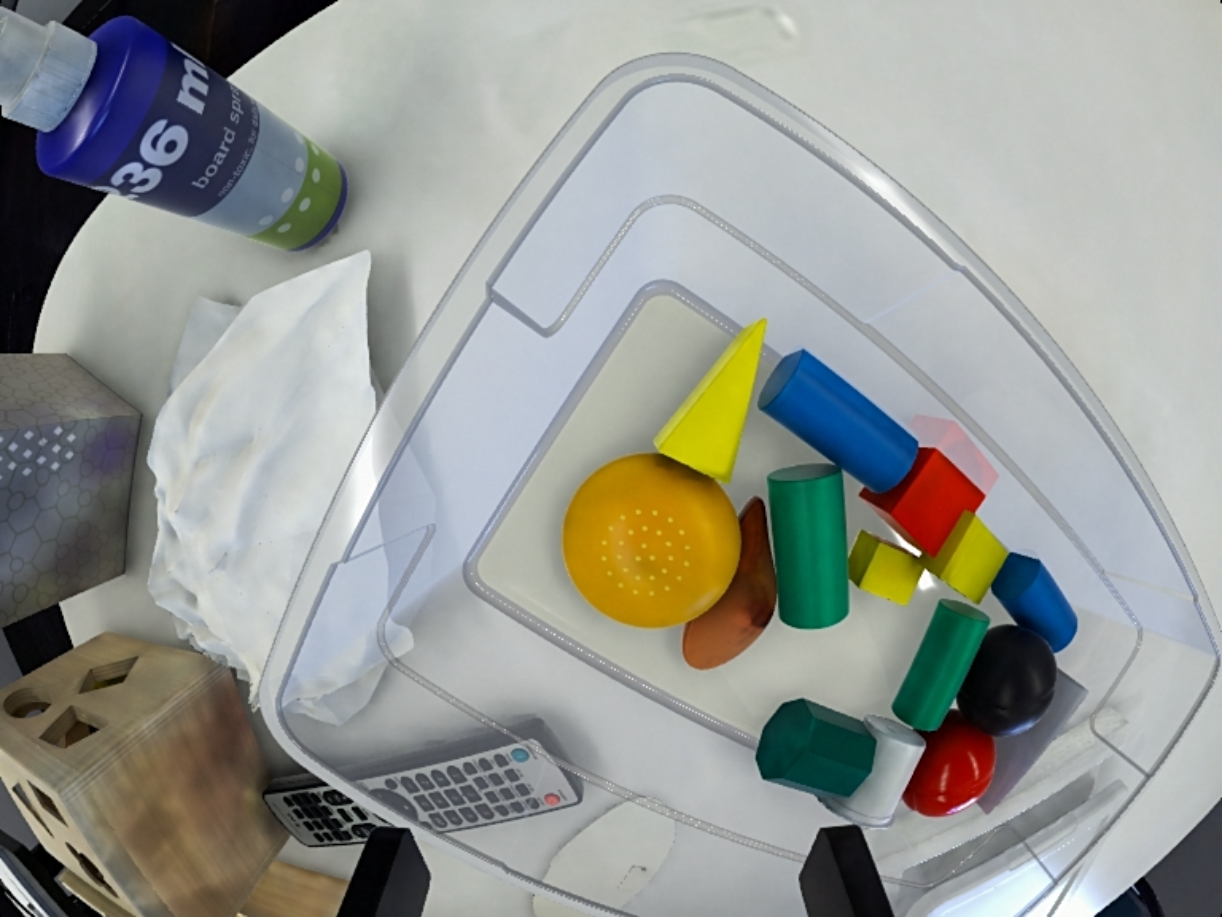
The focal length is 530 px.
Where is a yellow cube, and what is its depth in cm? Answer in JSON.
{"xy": [887, 570], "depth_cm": 19.3}
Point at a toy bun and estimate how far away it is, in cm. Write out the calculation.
Pixel: (664, 511)
Edge pixels: (569, 502), (730, 582)
Size in pixels = √((730 − 569)² + (582 − 502)²) = 180 px
True size ≈ 6.9 cm
Distance = focal length × true size / size in pixels = 530 × 6.9 / 180 = 20.3 cm
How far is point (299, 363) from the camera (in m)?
0.174
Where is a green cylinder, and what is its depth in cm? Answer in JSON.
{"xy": [950, 653], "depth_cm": 19.2}
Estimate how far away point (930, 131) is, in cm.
18.7
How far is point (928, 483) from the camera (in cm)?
17.6
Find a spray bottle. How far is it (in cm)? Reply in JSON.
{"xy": [145, 97], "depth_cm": 7.5}
